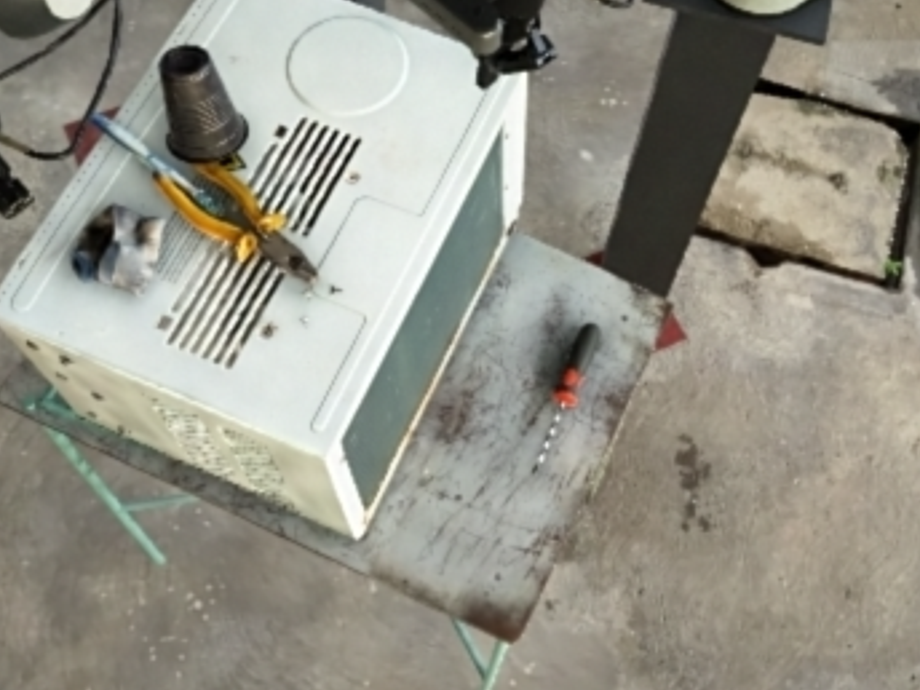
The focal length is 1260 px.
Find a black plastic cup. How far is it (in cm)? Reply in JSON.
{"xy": [191, 78], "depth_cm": 113.5}
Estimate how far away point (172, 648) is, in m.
2.071
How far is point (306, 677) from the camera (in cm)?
207.4
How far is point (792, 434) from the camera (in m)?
2.350
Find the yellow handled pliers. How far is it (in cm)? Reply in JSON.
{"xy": [300, 268], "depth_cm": 116.1}
